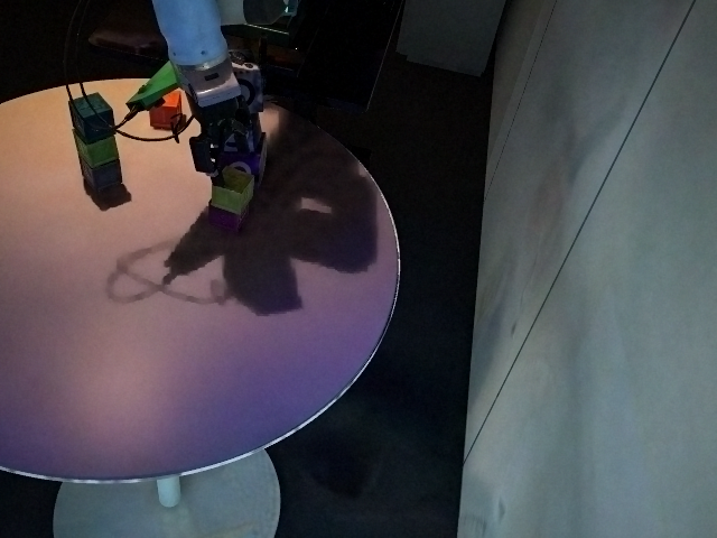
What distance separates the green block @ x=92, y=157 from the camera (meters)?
1.29
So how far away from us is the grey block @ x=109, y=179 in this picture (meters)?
1.34
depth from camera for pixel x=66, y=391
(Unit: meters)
1.07
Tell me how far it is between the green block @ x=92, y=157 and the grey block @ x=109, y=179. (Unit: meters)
0.06
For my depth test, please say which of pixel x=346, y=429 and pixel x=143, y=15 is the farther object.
pixel x=346, y=429
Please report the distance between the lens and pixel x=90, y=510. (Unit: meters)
2.02
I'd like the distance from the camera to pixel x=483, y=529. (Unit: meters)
1.82
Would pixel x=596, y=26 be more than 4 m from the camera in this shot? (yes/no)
no
